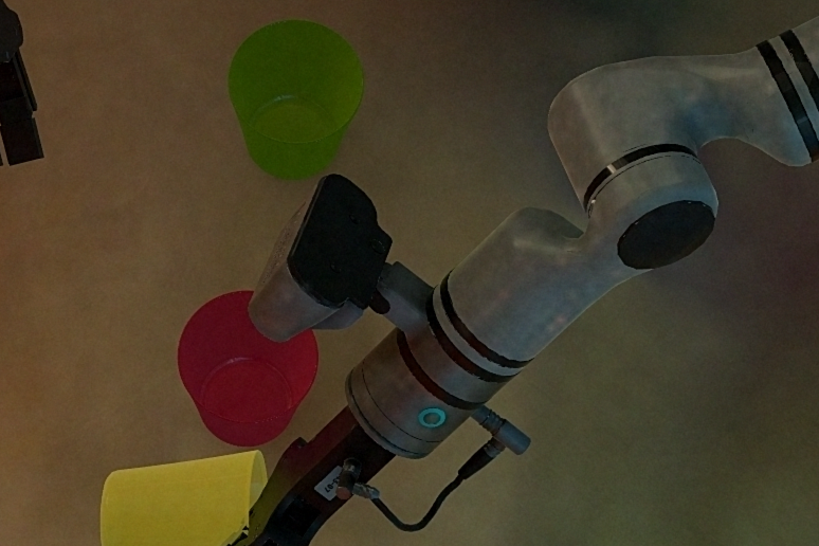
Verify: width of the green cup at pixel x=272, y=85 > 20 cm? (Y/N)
N.
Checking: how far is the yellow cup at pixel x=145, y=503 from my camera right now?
147 cm.
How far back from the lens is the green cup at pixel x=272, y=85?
164 cm.
